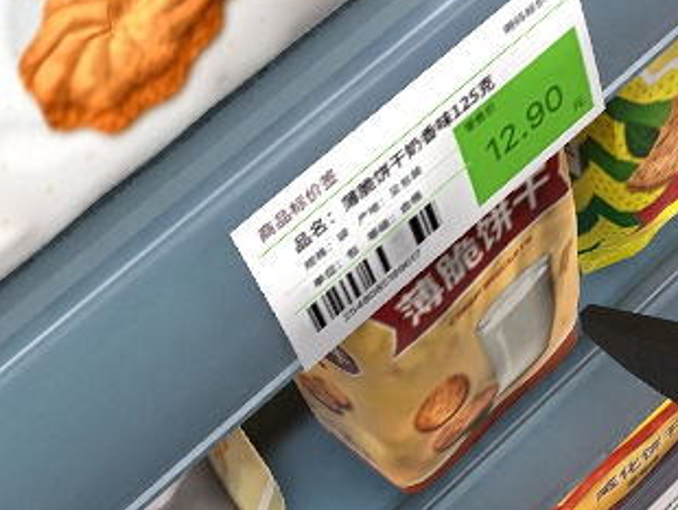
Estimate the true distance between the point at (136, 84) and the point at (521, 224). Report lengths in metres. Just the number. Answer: 0.198
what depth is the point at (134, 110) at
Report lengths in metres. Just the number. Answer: 0.242
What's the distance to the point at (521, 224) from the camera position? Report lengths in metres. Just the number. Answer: 0.420
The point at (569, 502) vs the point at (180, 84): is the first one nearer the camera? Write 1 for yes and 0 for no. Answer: 0
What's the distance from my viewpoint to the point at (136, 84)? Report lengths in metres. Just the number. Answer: 0.239
